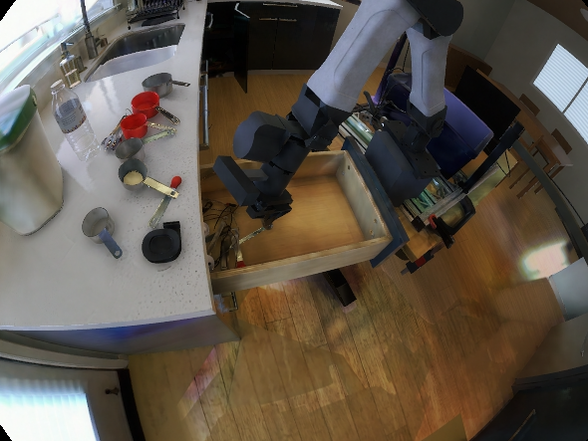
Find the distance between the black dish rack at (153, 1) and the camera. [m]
1.050 metres
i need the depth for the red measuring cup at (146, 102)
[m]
0.509 metres
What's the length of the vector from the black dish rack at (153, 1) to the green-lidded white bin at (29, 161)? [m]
1.743 metres
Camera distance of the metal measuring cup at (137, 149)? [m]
0.437 metres
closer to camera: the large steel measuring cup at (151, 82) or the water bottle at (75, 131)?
The water bottle
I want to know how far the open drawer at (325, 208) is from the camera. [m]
0.618 metres
